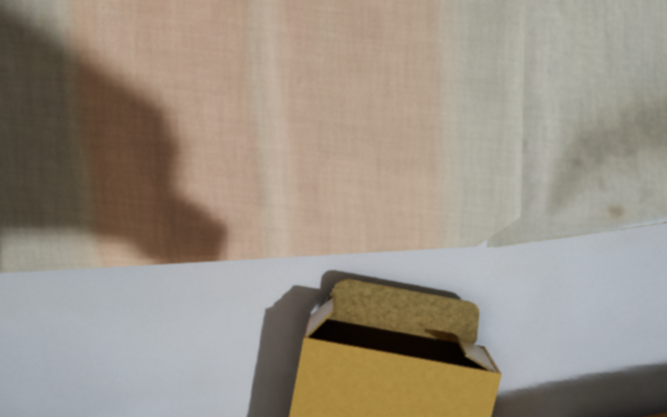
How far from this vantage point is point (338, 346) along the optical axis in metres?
0.302

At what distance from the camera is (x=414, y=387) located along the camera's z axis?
0.303 meters

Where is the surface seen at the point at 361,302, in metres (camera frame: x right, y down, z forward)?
(0.015, 0.052, 0.330)

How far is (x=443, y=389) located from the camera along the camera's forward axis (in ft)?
0.994

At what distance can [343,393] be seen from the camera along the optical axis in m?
0.305

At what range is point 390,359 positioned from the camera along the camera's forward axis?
302mm

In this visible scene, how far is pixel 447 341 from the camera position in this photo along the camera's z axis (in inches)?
13.36

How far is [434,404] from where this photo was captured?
0.998ft

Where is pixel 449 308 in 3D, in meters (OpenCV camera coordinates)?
(0.062, 0.054, 0.326)

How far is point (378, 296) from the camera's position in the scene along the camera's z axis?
0.326 metres

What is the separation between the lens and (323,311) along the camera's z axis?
319 millimetres
